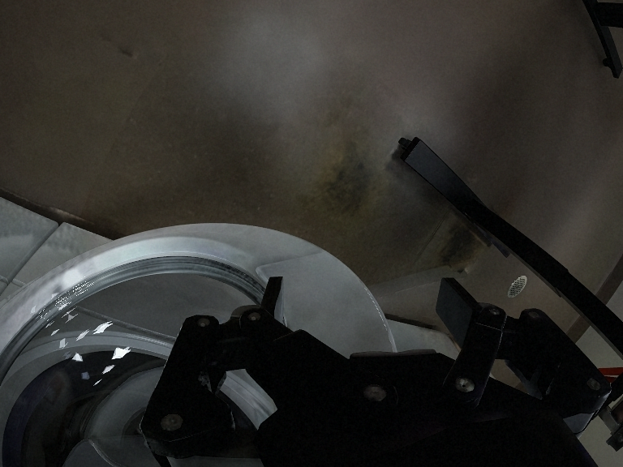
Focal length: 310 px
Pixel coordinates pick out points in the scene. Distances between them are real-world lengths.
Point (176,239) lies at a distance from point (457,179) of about 0.704 metres.
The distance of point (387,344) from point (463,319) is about 0.071 metres.
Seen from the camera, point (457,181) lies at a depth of 0.760 metres.
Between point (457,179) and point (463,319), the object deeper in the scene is point (457,179).
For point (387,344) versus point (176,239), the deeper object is point (176,239).
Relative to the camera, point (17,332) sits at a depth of 0.264 metres.
